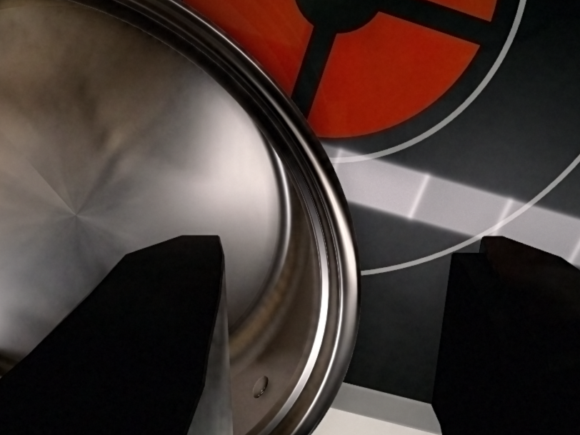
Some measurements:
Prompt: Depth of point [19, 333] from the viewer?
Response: About 134 mm.

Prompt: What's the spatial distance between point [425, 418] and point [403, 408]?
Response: About 6 mm.

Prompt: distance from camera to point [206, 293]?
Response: About 66 mm.

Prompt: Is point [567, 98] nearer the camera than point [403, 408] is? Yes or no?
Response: Yes.

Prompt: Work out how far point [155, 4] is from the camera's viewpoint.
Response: About 77 mm.

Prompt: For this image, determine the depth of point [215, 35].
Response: About 79 mm.

